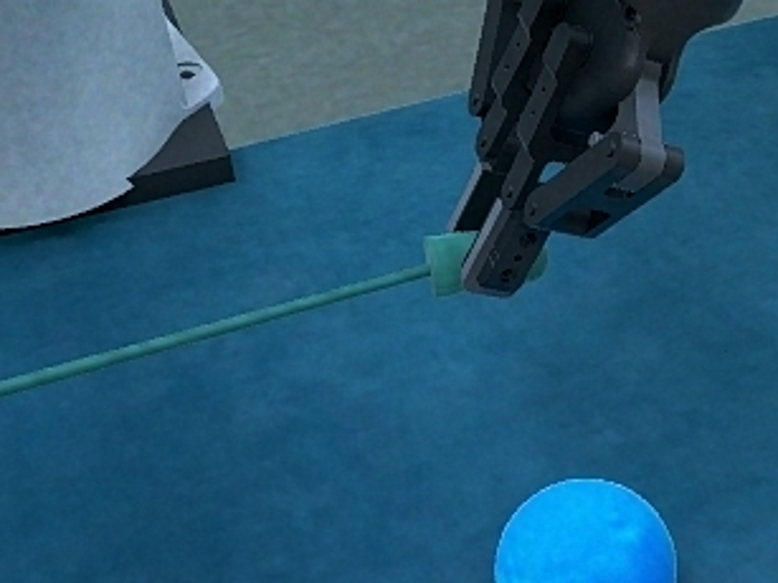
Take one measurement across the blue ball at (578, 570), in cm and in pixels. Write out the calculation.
Real span ≈ 6.2 cm
Endpoints: (494, 570), (675, 570)
Span in pixels = 675 - 494 = 181 px
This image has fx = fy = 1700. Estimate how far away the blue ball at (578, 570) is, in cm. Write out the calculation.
Depth = focal length × real span / span in pixels = 1700 × 6.2 / 181 = 58.2 cm
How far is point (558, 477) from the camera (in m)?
0.669
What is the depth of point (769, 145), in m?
0.818
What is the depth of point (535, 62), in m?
0.577
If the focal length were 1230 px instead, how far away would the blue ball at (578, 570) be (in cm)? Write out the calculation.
Depth = focal length × real span / span in pixels = 1230 × 6.2 / 181 = 42.1 cm
